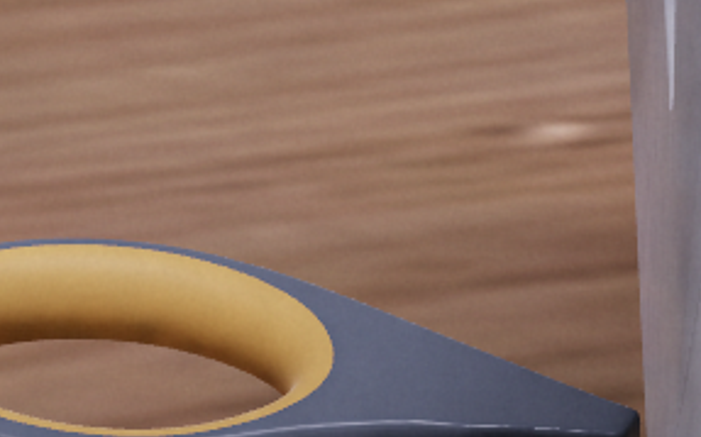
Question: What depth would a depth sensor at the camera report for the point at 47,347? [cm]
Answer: 58.7

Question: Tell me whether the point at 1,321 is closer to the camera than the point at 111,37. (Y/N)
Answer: Y

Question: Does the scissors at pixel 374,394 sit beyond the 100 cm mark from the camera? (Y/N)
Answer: N

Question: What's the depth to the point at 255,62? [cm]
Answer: 64.6

